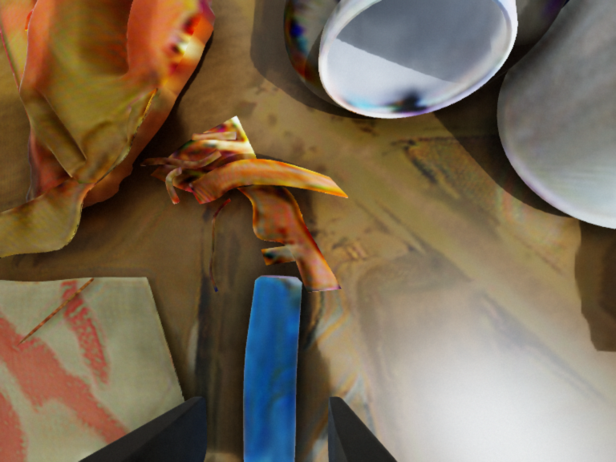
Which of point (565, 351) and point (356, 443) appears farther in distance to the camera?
point (565, 351)

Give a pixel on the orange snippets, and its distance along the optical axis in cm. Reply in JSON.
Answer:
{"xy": [224, 159], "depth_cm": 8.7}

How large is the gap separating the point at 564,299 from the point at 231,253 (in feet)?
0.305

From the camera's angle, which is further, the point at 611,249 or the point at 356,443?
the point at 611,249

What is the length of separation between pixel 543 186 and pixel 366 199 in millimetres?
43

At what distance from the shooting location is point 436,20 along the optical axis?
0.238 ft

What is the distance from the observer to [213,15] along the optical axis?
83mm

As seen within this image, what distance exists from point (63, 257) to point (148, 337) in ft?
0.135

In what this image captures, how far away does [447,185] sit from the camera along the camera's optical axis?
8.1cm

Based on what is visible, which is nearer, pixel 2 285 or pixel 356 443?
pixel 356 443

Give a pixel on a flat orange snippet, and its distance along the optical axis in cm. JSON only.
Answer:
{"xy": [277, 209], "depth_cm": 8.2}

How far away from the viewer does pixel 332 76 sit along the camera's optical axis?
67 millimetres

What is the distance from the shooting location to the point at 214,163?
0.087m

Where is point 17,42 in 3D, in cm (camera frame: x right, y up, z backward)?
(-10.3, 6.7, -9.8)

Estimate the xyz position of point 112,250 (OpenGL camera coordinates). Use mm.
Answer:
(-63, -6, -90)

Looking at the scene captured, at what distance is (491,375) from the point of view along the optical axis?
7.3 cm

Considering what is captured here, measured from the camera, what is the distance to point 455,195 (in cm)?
8.0

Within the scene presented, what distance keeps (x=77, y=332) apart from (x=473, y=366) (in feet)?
0.375

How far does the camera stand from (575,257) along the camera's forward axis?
0.075 metres
